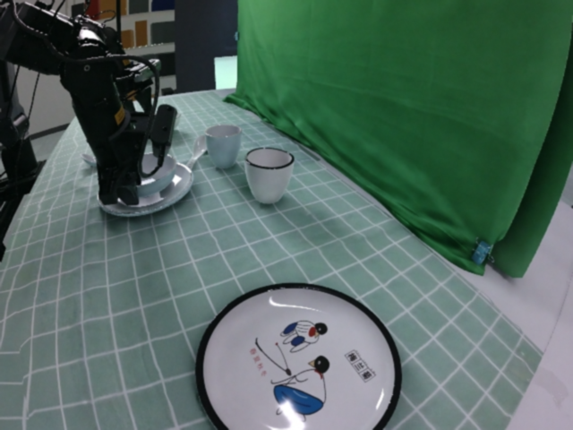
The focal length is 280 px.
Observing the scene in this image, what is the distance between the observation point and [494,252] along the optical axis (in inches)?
13.86

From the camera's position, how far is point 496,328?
0.266 meters

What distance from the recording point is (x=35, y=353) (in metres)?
0.191

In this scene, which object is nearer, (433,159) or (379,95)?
(433,159)

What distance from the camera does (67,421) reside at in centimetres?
14.9

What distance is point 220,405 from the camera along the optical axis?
0.190 m

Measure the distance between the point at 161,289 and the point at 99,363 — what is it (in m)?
0.115

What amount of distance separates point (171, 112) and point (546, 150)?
49.7cm

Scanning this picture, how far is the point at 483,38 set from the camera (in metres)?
0.241

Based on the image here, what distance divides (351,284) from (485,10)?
399mm

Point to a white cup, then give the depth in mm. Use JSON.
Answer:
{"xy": [272, 171], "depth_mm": 393}

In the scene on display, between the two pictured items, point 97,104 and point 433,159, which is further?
point 433,159

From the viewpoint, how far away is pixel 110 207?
1.282 ft

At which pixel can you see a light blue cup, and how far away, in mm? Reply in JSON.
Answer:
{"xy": [224, 142], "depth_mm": 487}

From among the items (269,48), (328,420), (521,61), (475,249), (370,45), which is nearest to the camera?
(328,420)

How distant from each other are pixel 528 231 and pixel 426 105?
9.56 inches

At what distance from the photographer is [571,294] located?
11.79 inches

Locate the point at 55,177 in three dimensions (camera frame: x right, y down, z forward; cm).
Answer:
(-53.3, -8.6, 48.1)

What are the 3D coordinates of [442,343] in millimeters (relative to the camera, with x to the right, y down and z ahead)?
(176, 145, 256)
